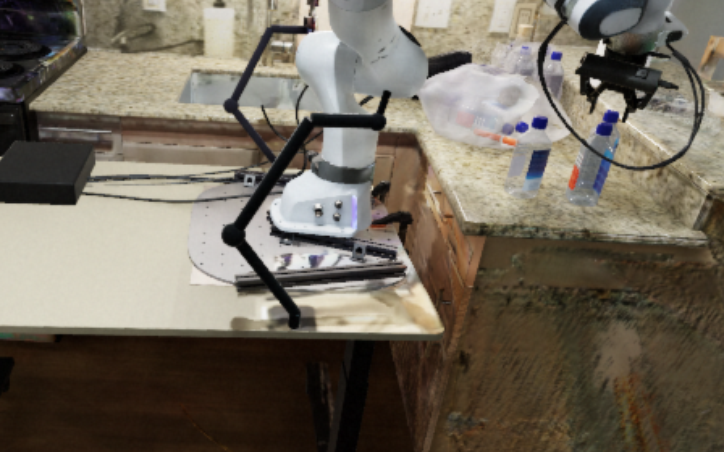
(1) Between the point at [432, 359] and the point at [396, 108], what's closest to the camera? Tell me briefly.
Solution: It's the point at [432, 359].
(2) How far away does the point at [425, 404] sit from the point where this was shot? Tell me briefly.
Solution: Looks like 1.67 m.
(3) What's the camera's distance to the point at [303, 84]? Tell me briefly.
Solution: Roughly 2.20 m from the viewpoint.
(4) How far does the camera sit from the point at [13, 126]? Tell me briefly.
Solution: About 1.62 m.
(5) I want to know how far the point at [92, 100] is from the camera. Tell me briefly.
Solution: It's about 1.73 m away.
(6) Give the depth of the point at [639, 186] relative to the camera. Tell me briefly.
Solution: That's 1.61 m.
